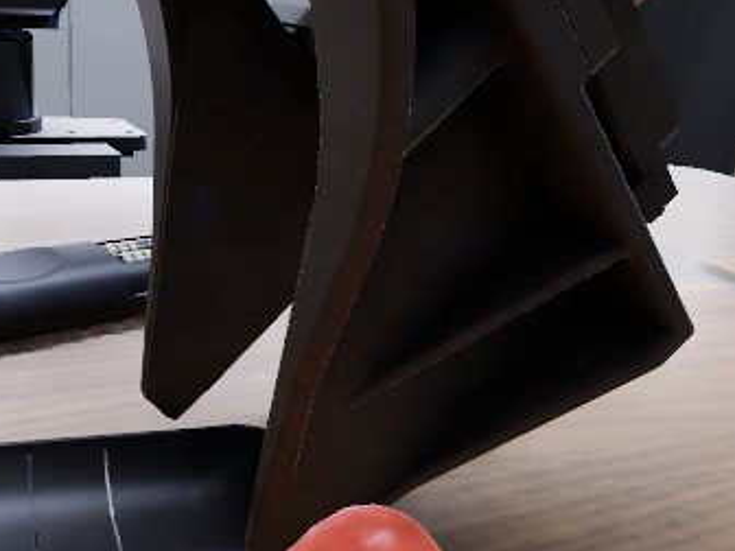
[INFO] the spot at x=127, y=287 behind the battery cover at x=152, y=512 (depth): 8.9 cm
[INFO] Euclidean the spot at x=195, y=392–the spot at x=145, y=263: 8.5 cm
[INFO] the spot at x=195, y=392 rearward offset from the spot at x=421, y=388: 5.2 cm
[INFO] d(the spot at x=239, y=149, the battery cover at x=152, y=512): 7.9 cm
